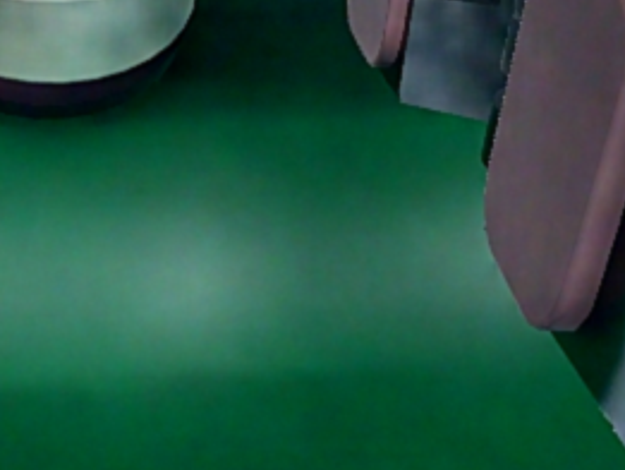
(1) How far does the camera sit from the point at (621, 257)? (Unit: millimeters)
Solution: 69 mm
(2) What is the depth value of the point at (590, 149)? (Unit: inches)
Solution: 2.7 in
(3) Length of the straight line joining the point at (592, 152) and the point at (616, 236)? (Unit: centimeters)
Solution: 0.7 cm
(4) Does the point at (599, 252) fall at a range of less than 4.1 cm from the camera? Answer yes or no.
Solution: no
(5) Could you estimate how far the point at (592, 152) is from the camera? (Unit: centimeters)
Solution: 6.7 cm
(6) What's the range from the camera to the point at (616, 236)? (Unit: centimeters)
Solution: 6.9 cm
